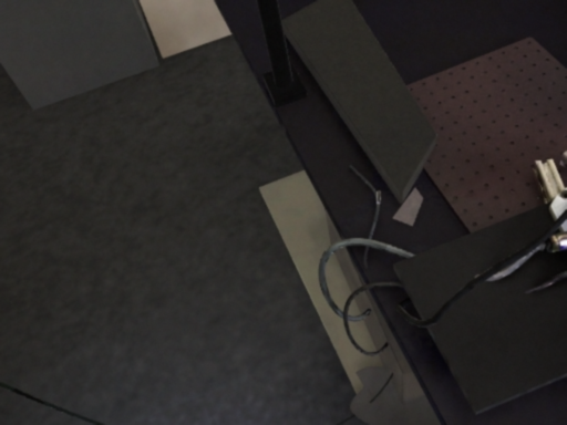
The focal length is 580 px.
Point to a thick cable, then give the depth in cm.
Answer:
[398, 252], 77.1 cm

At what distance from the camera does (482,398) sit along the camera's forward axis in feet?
2.060

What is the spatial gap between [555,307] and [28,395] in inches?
23.96

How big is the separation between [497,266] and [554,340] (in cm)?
18.2

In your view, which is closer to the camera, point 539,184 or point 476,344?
point 476,344

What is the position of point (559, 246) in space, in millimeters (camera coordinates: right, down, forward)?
(329, 40, 687)

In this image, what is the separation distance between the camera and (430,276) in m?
0.724

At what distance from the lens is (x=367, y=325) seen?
1.386m

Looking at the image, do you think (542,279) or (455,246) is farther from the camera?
(455,246)

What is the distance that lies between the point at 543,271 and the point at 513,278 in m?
0.037

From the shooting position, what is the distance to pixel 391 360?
1189mm

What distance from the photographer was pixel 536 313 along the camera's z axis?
0.674 metres

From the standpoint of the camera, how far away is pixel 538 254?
71.8 centimetres

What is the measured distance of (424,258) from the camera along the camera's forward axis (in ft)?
2.428

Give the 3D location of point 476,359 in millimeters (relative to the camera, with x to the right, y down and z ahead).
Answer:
(219, 166, 654)

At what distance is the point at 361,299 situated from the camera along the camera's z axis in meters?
1.323

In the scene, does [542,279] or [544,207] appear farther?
[544,207]

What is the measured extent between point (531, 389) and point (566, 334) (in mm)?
79
